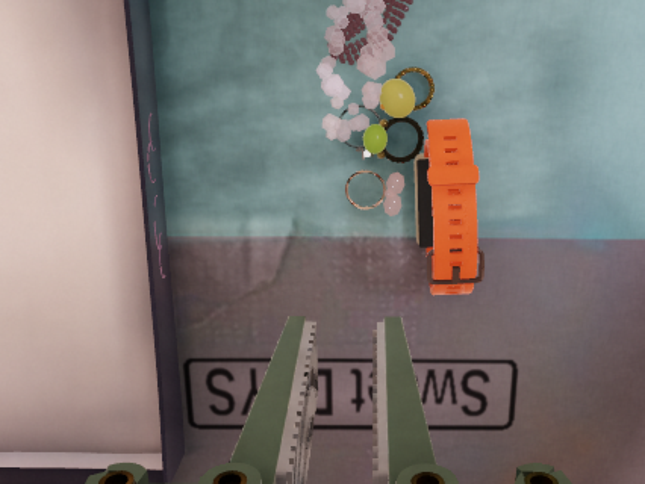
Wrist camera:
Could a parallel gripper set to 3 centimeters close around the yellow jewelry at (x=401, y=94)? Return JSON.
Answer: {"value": true}
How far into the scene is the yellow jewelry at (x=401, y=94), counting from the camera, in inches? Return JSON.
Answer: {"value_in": 12.7}
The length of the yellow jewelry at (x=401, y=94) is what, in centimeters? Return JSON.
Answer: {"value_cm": 2.5}
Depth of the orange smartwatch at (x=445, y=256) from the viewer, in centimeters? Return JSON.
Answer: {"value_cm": 29.3}
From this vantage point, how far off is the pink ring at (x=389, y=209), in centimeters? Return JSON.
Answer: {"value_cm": 34.5}
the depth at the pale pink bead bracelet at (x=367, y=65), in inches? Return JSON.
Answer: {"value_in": 12.4}
